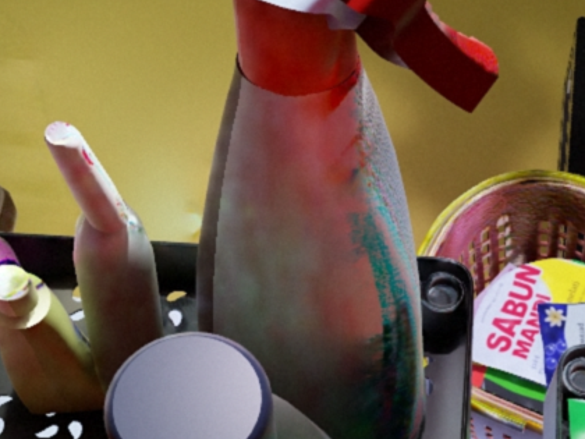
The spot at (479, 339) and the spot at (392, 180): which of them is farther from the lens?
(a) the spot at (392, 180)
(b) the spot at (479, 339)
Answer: (b) the spot at (479, 339)
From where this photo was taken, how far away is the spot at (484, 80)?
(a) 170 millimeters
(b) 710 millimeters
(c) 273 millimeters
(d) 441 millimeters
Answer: (c) 273 millimeters
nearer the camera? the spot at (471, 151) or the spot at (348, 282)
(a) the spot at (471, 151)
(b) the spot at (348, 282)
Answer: (b) the spot at (348, 282)
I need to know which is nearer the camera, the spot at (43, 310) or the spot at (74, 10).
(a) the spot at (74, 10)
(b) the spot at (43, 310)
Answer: (b) the spot at (43, 310)
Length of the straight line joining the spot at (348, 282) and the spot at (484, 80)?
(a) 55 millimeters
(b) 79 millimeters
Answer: (b) 79 millimeters
